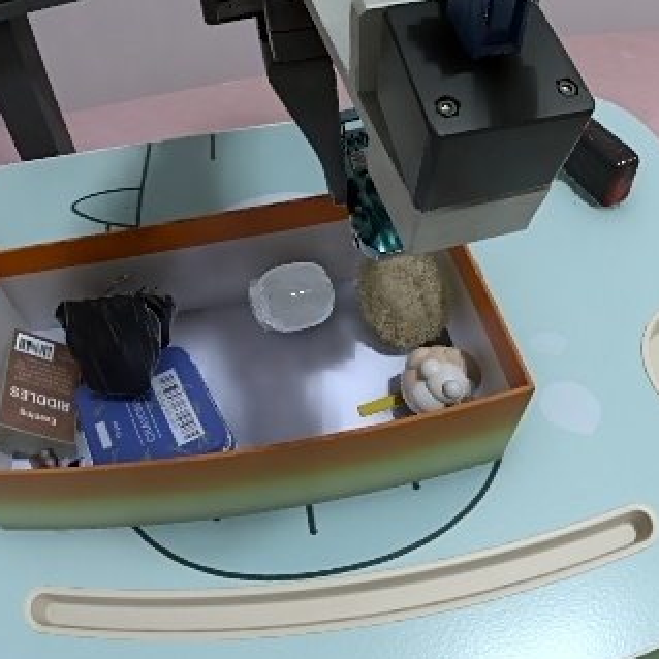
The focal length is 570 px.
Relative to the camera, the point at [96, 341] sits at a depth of 0.224 meters.
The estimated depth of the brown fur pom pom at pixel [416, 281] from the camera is 0.260 meters.
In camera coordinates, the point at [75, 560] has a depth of 0.234 meters.
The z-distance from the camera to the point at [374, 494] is 0.252 meters.
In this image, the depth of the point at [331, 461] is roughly 0.212 meters.
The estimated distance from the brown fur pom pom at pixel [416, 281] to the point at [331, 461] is 0.095 meters.
